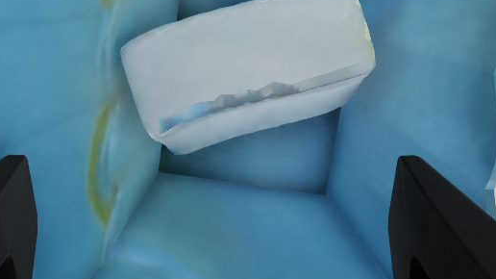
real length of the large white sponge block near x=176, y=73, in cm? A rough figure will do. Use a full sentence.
End to end, the large white sponge block near x=176, y=73 spans about 5 centimeters.
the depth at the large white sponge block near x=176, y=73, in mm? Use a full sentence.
The estimated depth of the large white sponge block near x=176, y=73 from the camera is 160 millimeters.
